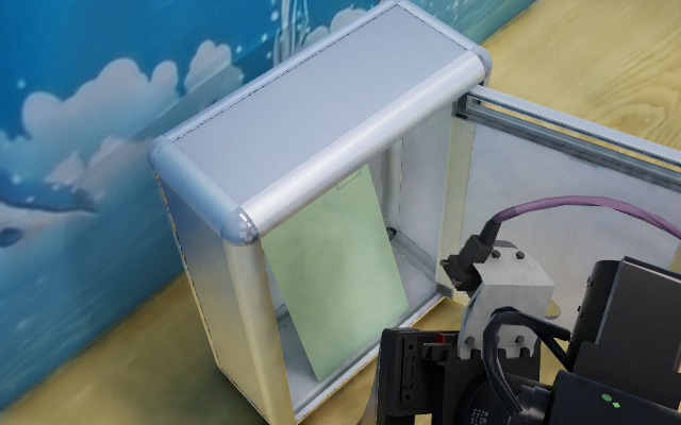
Estimate the distance that separates the spot at [625, 172] and the spot at [268, 291]. (in centimetres) Number only.
=> 23.3
Estimate the distance that separates the spot at [559, 321] and the spot at [233, 410]. (in centimetres) Number only.
=> 28.0
Estimate the distance that separates the spot at [459, 420] and the spot at [5, 356]. (in centimetres) Number only.
=> 36.6
Can you tell me whether the spot at [233, 410] or the spot at [625, 172] is closer to the camera?
=> spot at [625, 172]
camera to the spot at [5, 356] distance pls
(in centimetres) Number only.
=> 61.6
What's the depth of the spot at [541, 28] in this frame (centimetres)? Number only.
=> 95.7
